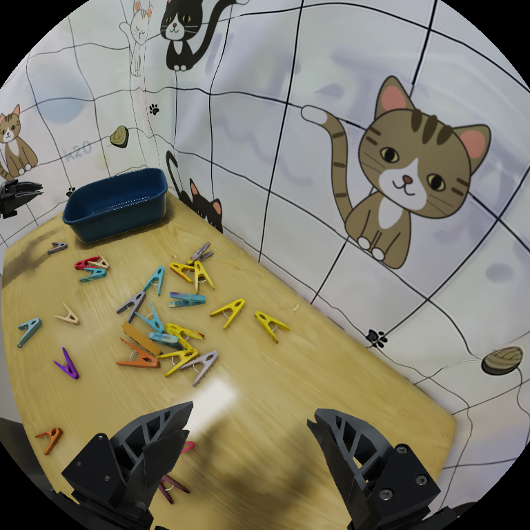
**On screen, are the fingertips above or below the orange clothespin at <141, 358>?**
below

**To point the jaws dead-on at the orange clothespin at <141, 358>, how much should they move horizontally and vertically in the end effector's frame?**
150 mm to the left; 31 mm down

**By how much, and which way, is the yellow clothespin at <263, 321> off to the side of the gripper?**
7 mm to the right

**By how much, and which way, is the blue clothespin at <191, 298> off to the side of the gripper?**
97 mm to the left

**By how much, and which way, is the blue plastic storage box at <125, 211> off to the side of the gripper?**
253 mm to the left

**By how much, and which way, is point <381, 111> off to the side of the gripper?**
109 mm to the right

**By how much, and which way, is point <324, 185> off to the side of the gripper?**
73 mm to the right

